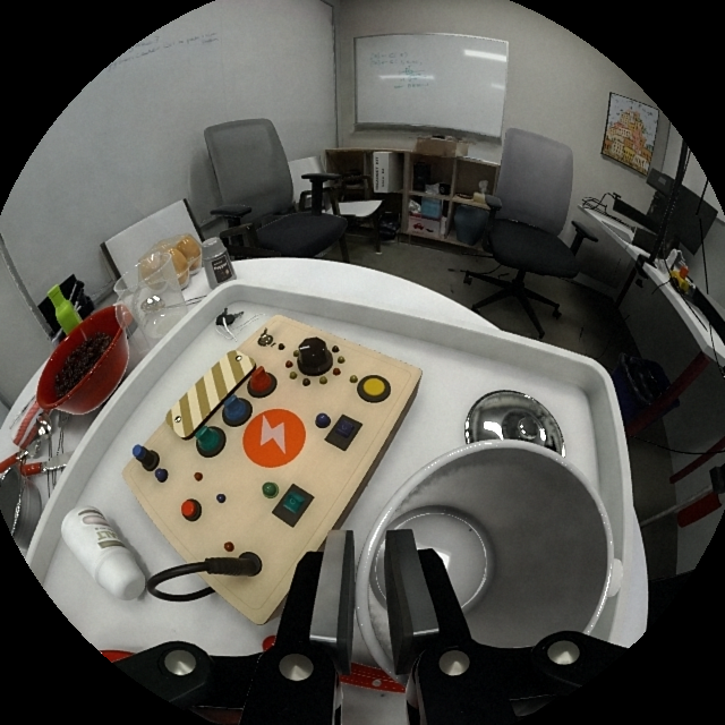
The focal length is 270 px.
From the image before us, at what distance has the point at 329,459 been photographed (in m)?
0.15

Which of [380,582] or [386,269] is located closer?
[380,582]

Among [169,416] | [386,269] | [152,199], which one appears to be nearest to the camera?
[169,416]

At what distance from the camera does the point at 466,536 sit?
0.408 feet

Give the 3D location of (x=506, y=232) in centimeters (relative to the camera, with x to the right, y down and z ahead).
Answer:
(81.7, -73.4, 125.3)

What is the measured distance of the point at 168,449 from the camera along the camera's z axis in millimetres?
145

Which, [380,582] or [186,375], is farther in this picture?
[186,375]

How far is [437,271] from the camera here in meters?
1.83

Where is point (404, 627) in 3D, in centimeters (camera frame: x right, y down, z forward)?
(0.7, 4.7, 3.1)

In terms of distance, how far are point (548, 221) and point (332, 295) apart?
168.5 centimetres

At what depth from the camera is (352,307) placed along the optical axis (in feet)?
0.84

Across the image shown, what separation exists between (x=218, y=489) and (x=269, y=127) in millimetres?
1616

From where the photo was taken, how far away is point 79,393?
15.8 cm

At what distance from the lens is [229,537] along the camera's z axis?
112 mm

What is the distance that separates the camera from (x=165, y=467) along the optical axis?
0.447 feet

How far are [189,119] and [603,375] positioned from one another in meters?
1.65

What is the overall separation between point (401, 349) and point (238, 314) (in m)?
0.19
